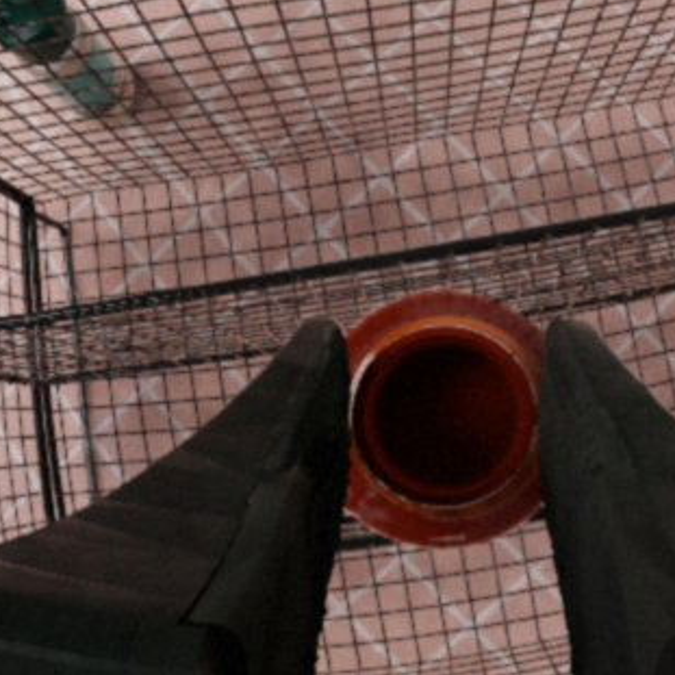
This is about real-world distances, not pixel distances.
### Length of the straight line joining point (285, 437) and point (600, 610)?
approximately 3.5 cm

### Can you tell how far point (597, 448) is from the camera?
approximately 8.2 cm

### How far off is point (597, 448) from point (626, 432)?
approximately 0.4 cm

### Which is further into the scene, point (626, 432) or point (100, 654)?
point (626, 432)

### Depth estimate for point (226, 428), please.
approximately 8.9 cm

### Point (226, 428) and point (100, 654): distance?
approximately 4.0 cm

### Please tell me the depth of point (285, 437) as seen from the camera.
approximately 8.7 cm

